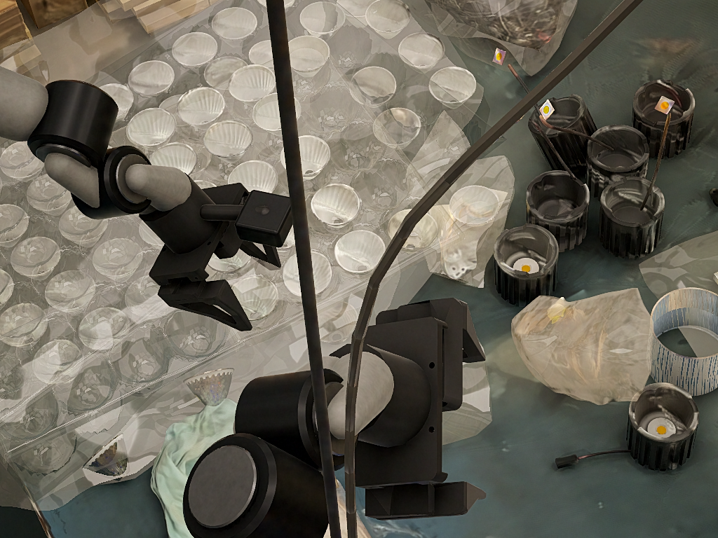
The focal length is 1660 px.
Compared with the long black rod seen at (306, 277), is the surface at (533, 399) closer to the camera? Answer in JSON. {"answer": false}
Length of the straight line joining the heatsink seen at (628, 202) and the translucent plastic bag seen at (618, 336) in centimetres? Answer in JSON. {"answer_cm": 23}
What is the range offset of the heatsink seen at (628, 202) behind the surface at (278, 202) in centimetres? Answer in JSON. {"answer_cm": 22}
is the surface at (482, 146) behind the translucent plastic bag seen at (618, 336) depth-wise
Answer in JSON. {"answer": false}
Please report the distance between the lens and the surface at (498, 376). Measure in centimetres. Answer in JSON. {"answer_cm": 156}
